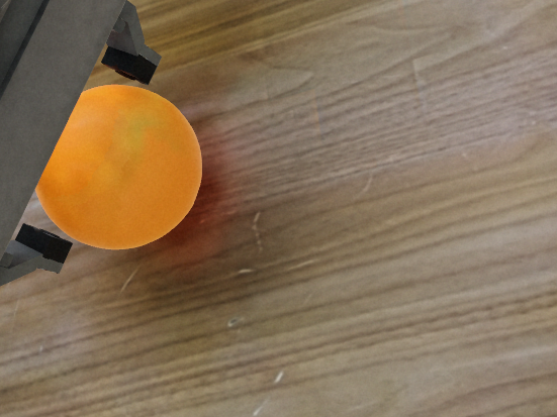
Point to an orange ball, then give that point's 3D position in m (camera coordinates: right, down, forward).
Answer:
(130, 134), at (-0.064, -0.032, 0.422)

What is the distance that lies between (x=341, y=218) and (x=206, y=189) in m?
0.075

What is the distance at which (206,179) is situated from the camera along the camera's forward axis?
1.576ft

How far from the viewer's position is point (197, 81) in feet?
1.631

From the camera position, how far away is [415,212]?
427 mm

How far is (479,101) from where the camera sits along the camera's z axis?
1.398ft

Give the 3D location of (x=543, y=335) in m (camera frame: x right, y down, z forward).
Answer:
(0.109, 0.053, 0.390)

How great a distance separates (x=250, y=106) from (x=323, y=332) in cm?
12.2

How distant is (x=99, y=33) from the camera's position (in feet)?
1.264

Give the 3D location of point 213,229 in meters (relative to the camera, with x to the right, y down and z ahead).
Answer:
(-0.031, 0.010, 0.472)

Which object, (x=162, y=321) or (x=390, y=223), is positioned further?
(x=162, y=321)

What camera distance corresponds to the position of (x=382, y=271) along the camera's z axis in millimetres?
428

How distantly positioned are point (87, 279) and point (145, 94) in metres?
0.110

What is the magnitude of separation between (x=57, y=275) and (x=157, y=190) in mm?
109

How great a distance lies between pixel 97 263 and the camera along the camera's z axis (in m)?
0.497

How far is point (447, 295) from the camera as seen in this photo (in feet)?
1.352
